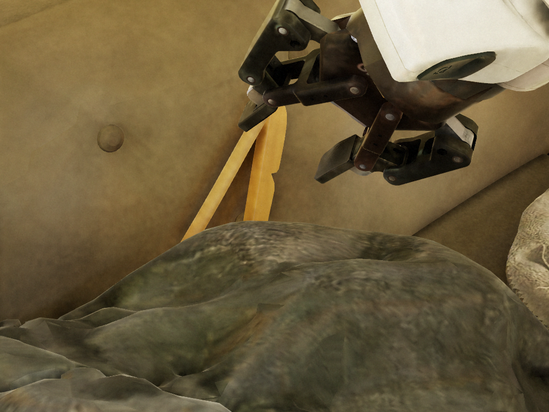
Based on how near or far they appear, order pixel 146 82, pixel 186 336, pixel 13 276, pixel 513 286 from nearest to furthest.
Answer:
pixel 186 336
pixel 13 276
pixel 146 82
pixel 513 286

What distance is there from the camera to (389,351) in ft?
1.247

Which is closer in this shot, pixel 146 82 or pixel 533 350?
pixel 533 350

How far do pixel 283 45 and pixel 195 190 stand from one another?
0.660 feet

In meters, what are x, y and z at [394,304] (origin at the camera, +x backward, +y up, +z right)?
(-0.394, -0.049, 0.060)

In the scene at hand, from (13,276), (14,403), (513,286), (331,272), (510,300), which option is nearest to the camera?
(14,403)

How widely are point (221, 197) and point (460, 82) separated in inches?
9.97

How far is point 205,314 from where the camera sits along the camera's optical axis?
0.403m

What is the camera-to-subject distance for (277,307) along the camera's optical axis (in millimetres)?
384

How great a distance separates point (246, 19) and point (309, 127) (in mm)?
102

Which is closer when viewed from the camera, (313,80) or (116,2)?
(313,80)

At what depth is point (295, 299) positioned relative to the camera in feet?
1.271

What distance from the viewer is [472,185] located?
0.790m

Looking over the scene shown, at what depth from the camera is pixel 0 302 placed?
1.681 feet

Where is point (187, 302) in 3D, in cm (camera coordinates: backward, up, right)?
(-45.4, -5.5, -4.9)

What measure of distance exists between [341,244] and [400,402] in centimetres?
14.5

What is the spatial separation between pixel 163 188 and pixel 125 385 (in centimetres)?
32.8

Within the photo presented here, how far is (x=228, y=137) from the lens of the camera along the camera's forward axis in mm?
594

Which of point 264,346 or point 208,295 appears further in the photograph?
point 208,295

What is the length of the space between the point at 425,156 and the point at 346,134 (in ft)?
0.710

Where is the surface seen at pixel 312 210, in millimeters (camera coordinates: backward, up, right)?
(-673, -3, 32)

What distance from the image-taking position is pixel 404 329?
0.387m

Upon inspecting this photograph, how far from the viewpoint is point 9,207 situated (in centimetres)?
50.0
